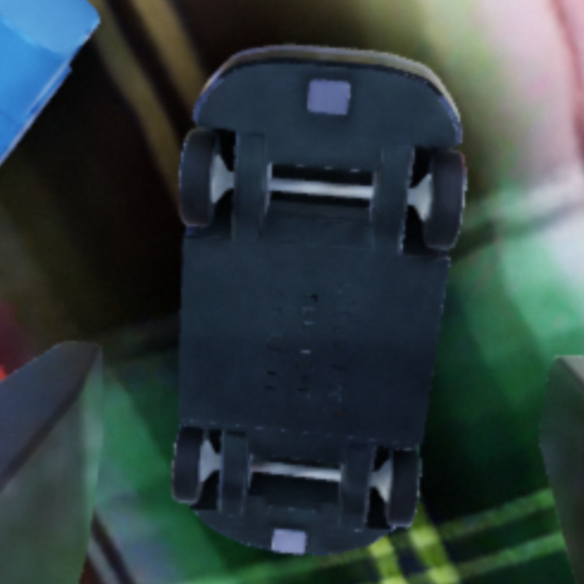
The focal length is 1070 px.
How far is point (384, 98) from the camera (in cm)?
10.2
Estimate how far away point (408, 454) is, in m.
0.12
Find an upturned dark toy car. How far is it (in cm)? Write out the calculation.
Position in the image: (351, 196)
Opposite edges: (181, 297), (443, 303)
Apparent size = sqrt((443 - 181)^2 + (303 - 297)^2) = 262 px
Physical size: about 2.7 cm
Distance from the camera = focal length * physical size / apparent size = 1070 * 2.7 / 262 = 11.0 cm
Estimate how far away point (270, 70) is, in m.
0.10
